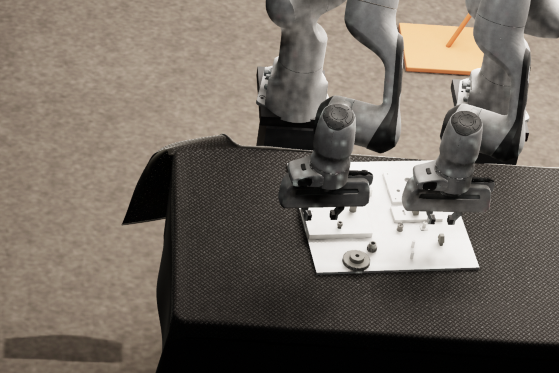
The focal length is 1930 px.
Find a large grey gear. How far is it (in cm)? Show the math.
Position in the image: (358, 261)
Endpoints: (342, 260), (370, 260)
Size in the image = 370 − 342 = 28 px
Real size ≈ 6.5 cm
Depth = focal length × real size ÷ size in the image = 1930 × 6.5 ÷ 28 = 448.0 cm
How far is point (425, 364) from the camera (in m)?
4.280
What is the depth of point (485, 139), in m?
4.297
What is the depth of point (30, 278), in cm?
534.7
